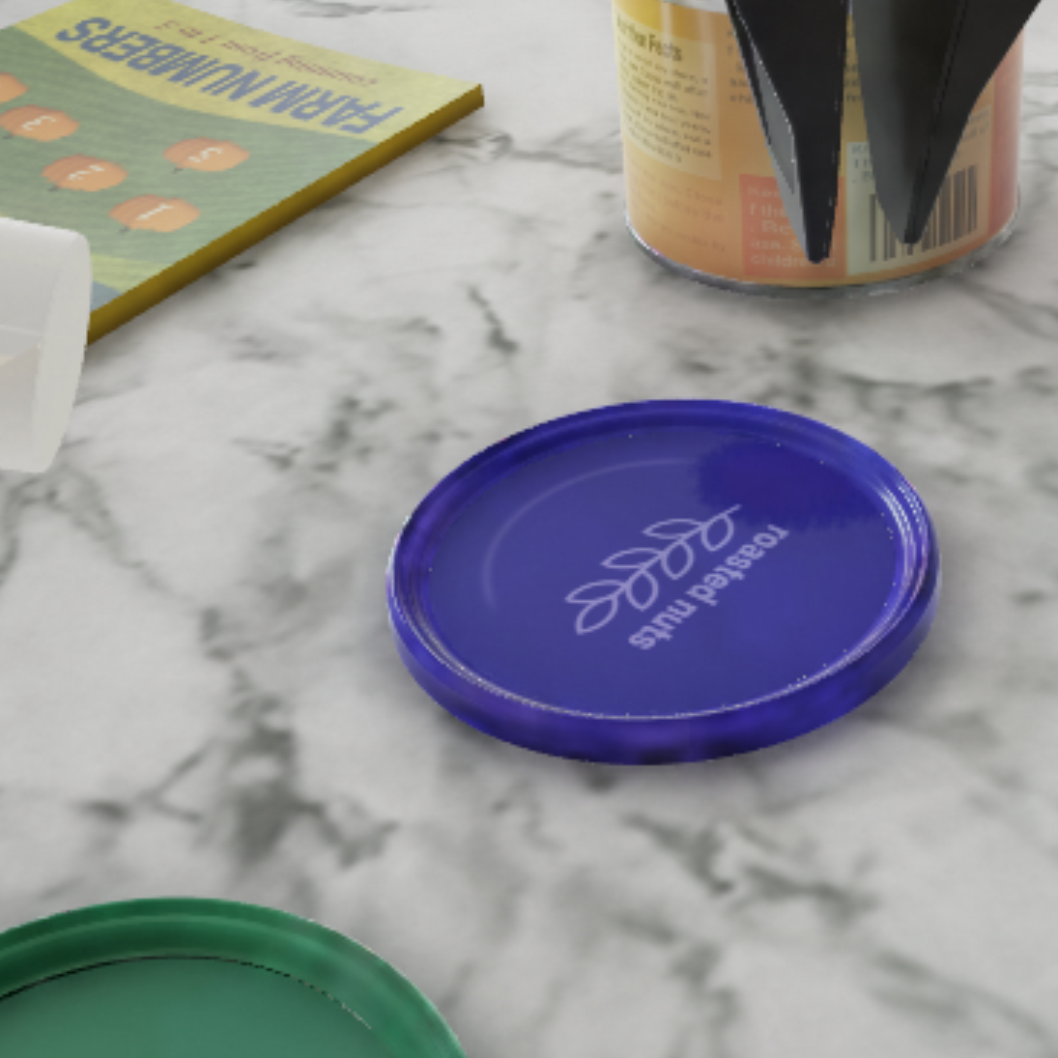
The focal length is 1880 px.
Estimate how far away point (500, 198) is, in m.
0.426
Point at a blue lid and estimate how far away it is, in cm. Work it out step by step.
Location: (546, 529)
Opposite edges: (385, 581), (939, 581)
Size in the image = 939 - 385 = 554 px
Physical size: about 8.6 cm
Distance from the camera = focal length * physical size / size in the image = 1880 * 8.6 / 554 = 29.2 cm
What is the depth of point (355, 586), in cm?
30.7
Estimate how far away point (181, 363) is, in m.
0.375
